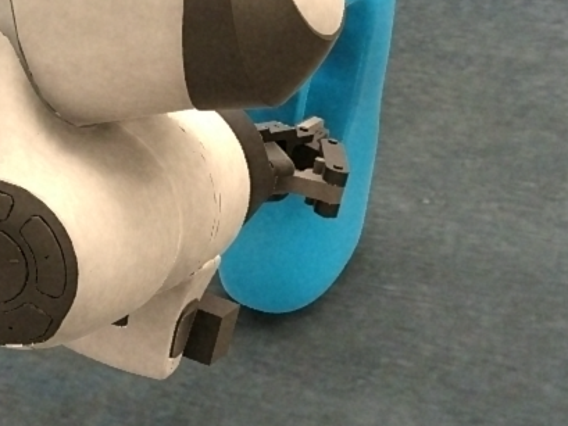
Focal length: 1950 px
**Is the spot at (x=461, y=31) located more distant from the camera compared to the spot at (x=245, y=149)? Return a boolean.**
true

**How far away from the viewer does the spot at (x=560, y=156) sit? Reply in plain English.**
1284 millimeters from the camera.

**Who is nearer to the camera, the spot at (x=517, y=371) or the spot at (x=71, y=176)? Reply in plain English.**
The spot at (x=71, y=176) sits closer.

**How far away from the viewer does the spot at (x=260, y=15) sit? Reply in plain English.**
The depth is 718 millimeters.

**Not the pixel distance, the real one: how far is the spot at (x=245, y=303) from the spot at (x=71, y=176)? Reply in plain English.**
About 394 millimeters.

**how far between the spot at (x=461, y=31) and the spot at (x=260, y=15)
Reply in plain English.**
Roughly 700 millimeters.

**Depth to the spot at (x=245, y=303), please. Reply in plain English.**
1123 millimeters or so.

